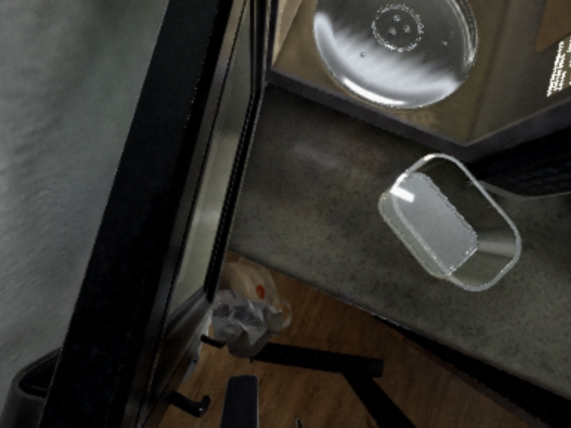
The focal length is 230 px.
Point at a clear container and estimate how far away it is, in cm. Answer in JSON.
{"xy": [452, 205], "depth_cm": 39.3}
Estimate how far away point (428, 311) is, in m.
0.374
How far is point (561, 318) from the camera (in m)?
0.383
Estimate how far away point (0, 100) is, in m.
0.118
